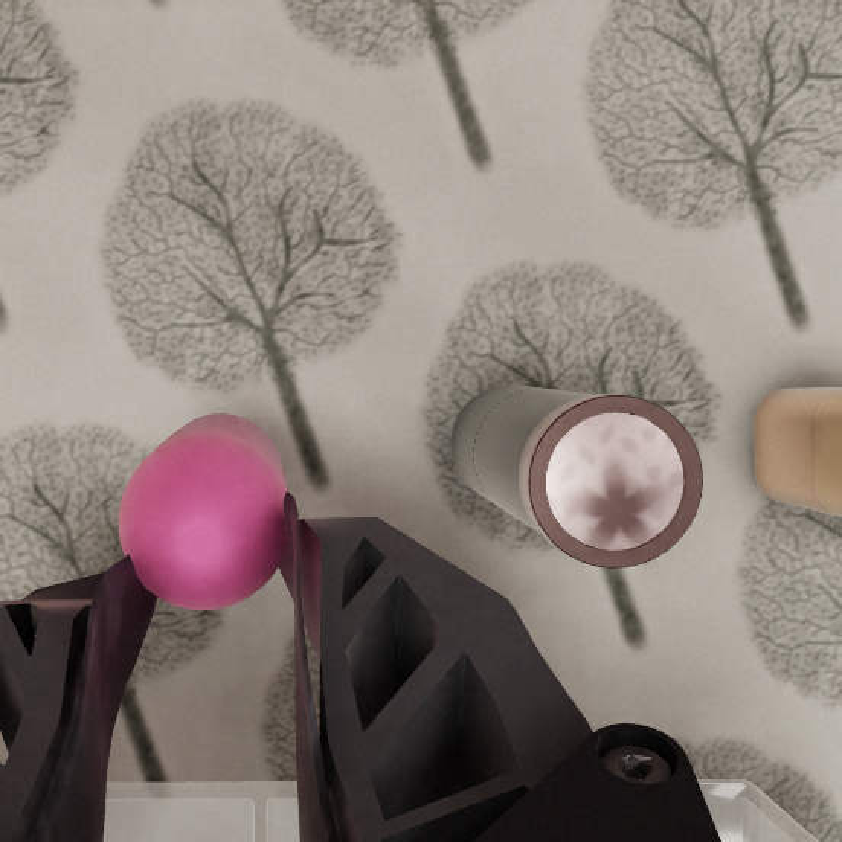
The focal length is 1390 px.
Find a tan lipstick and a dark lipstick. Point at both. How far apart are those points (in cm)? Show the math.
Tan lipstick: at (784, 467), depth ≈ 22.6 cm
Dark lipstick: at (467, 421), depth ≈ 22.7 cm
Gap across the image ≈ 5.2 cm
Depth gap = 22.7 - 22.6 = 0.1 cm
Distance = sqrt(gap across the image^2 + depth gap^2) = sqrt(5.2^2 + 0.1^2) = 5.2 cm
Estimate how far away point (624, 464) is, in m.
0.17
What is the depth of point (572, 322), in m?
0.24
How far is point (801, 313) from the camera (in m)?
0.24
